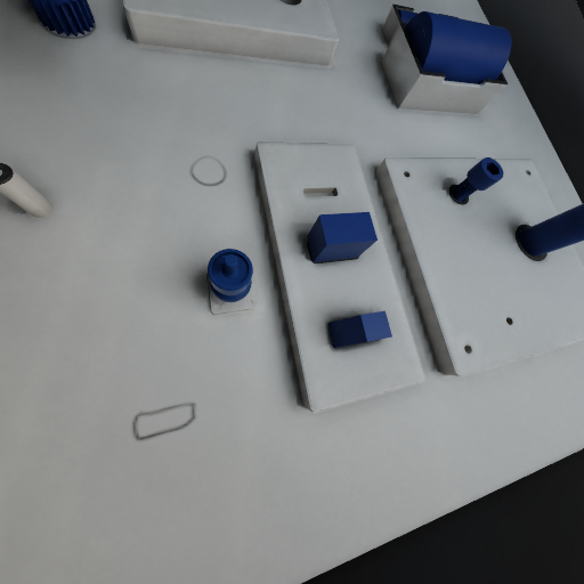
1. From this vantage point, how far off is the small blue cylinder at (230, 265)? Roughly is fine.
7 cm
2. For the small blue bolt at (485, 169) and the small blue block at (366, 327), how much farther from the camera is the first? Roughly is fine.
3 cm
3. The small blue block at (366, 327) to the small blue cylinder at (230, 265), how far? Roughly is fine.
5 cm
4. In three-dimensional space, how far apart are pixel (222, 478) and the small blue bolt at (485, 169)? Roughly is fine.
17 cm
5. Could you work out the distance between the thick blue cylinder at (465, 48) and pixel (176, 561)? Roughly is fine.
26 cm
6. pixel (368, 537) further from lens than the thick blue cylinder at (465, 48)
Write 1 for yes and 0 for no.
0
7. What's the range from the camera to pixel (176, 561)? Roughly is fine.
8 cm
